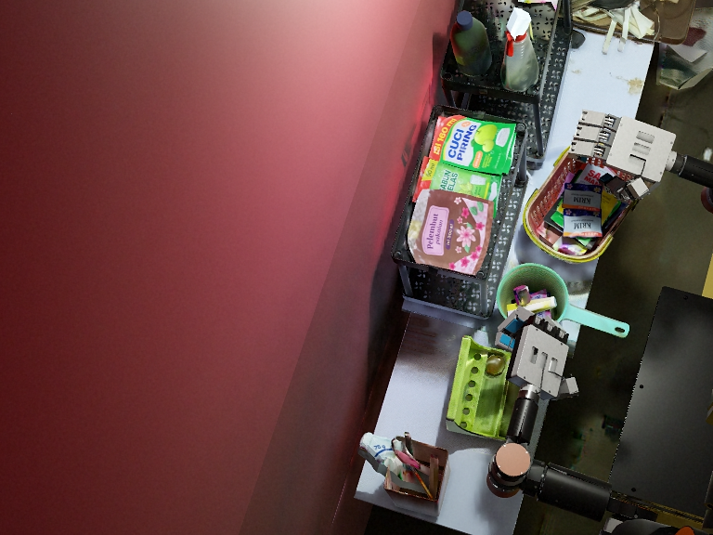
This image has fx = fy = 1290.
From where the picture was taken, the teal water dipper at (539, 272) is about 2.76 metres away.
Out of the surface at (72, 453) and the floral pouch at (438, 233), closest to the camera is the surface at (72, 453).
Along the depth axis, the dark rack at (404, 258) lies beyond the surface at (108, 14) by 1.42 metres.
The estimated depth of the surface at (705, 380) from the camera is 3.07 metres.
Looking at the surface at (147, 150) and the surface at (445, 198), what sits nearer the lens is the surface at (147, 150).
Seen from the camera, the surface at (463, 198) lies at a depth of 2.59 metres.
